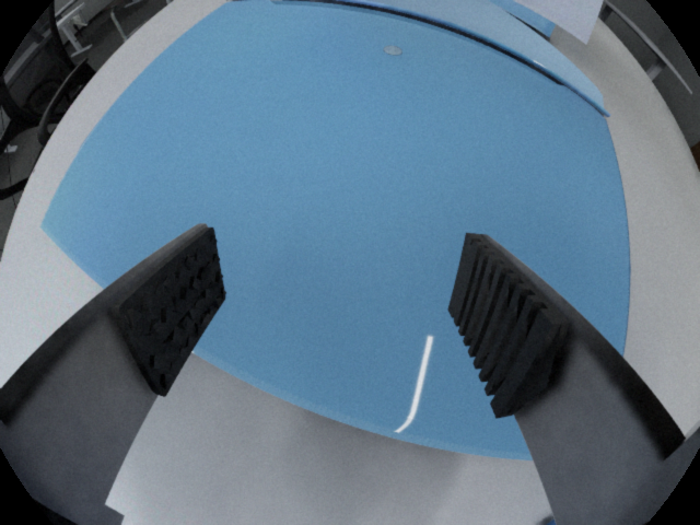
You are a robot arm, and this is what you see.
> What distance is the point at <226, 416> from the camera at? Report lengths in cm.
7.7
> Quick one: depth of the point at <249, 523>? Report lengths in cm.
6.5
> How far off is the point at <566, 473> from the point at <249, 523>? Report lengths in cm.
10.7
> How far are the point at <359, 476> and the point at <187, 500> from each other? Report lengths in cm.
7.2
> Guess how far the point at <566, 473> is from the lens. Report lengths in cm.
2.3
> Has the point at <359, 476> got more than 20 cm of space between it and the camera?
no
